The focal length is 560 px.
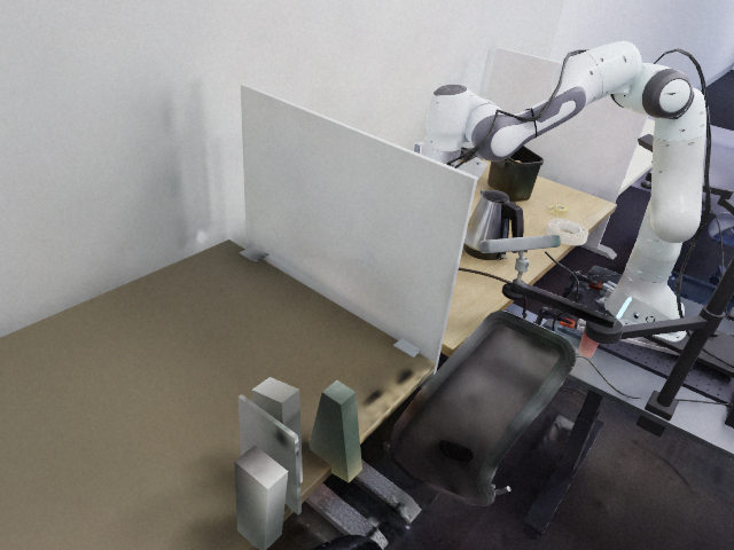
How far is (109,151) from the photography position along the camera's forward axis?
135.6 cm

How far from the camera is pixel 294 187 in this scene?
142.9 centimetres

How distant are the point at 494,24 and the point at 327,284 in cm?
168.7

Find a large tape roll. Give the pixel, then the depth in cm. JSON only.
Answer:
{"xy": [577, 228], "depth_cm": 188.5}

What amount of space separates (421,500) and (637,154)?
1.846 metres

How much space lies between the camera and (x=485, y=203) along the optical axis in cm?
164.4

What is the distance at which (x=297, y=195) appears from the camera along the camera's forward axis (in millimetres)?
1432

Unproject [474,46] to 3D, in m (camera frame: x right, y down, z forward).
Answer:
(0.470, -1.002, 2.460)

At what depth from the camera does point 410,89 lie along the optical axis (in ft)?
7.289

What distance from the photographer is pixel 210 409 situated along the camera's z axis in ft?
3.725

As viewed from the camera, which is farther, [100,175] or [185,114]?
[185,114]

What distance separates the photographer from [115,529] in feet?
2.991

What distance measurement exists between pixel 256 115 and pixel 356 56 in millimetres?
626

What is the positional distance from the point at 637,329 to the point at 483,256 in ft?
1.954

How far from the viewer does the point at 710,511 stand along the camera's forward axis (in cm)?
200.9

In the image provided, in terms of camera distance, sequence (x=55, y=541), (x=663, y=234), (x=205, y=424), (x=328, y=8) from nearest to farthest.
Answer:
1. (x=55, y=541)
2. (x=205, y=424)
3. (x=663, y=234)
4. (x=328, y=8)

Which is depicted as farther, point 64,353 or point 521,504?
point 521,504

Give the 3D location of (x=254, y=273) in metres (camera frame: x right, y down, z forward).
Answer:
(-0.311, -0.005, 1.545)
